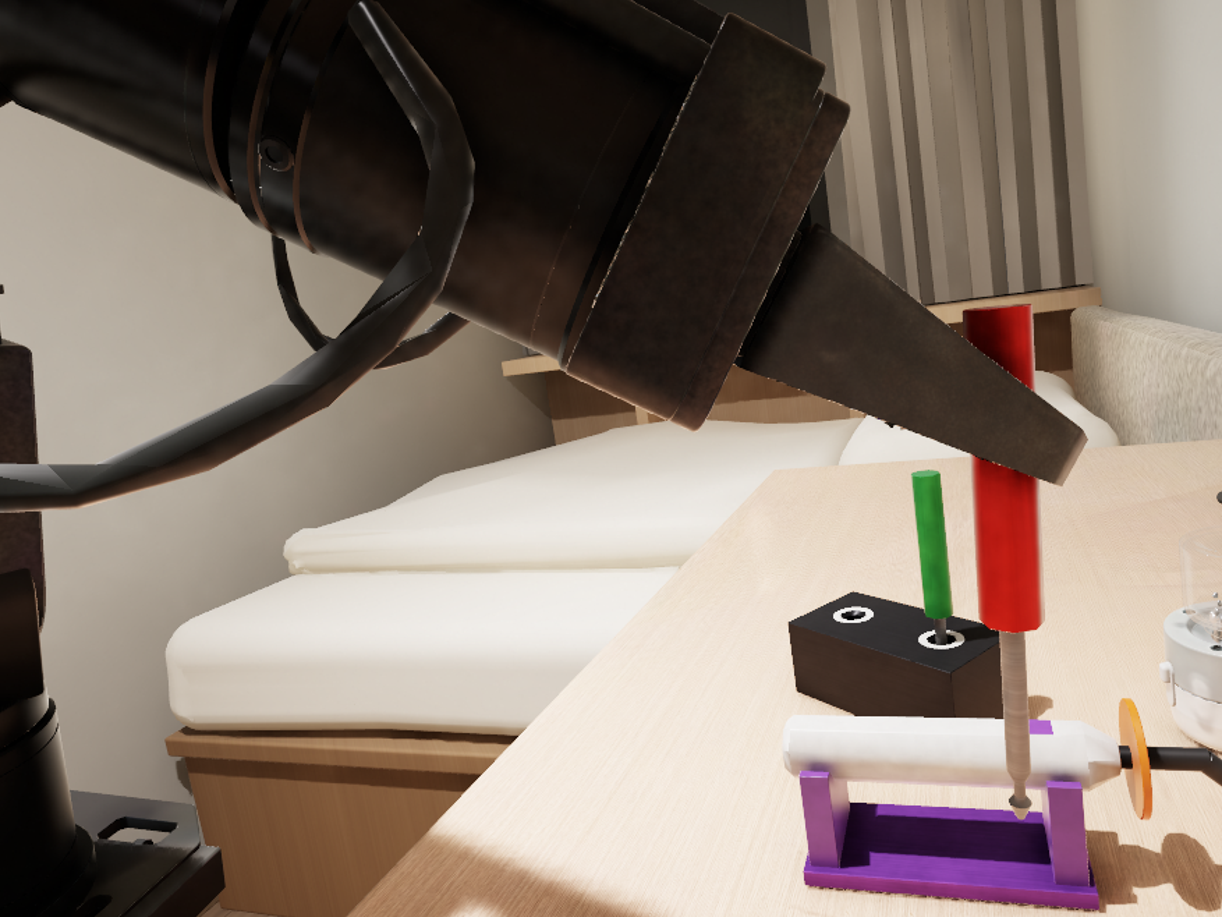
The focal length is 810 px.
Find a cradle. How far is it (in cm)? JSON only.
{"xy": [907, 838], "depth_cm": 28.6}
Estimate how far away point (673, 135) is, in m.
0.099
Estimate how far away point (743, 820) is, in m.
0.319
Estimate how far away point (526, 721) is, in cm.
118.5
